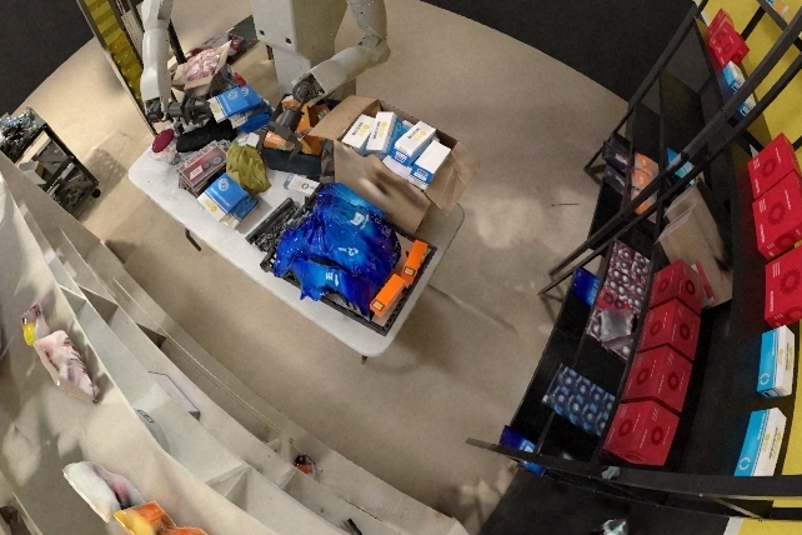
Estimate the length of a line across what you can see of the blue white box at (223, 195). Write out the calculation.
Real size: about 12.5 cm
Edges: (208, 211), (236, 183)
Apparent size = sqrt((236 - 208)^2 + (211 - 183)^2) = 40 px
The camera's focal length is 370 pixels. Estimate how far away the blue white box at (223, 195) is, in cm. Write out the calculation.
Depth = focal length * real size / apparent size = 370 * 12.5 / 40 = 115.6 cm
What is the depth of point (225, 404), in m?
1.531
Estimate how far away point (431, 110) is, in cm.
237.3
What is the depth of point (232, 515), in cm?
48.2
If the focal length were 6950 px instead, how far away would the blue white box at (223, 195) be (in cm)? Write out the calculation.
Depth = focal length * real size / apparent size = 6950 * 12.5 / 40 = 2171.9 cm
